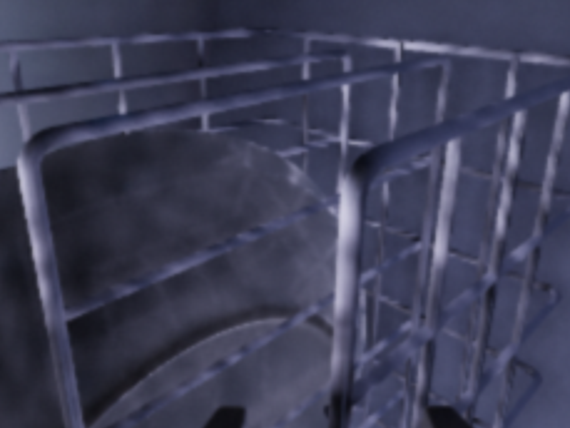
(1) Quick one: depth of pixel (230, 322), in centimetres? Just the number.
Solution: 11.5
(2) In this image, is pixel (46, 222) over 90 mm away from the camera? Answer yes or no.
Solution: No
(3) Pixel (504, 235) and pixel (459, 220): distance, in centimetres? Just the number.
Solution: 7.1
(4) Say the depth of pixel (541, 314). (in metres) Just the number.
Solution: 0.134
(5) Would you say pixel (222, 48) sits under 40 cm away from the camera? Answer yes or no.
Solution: Yes
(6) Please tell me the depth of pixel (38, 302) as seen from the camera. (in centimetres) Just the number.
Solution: 9.5
